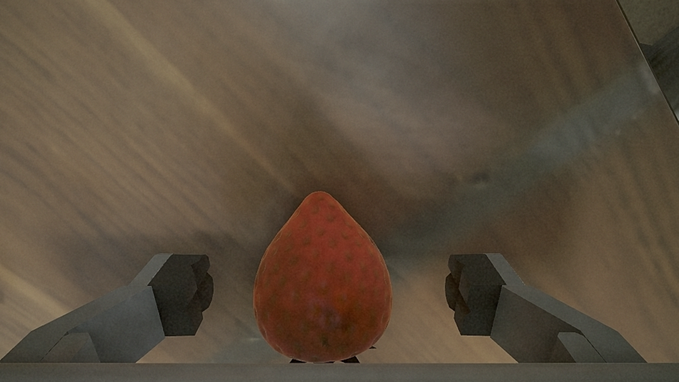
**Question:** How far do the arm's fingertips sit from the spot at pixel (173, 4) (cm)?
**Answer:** It's 9.0 cm.

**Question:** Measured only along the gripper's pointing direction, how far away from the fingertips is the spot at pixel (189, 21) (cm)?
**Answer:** Estimated 1.9 cm.

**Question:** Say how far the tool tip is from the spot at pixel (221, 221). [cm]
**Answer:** It measures 4.4 cm.

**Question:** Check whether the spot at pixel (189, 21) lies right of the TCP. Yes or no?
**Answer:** no

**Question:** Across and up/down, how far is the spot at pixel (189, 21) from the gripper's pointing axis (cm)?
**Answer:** Shift 4.0 cm left and 7.2 cm up.

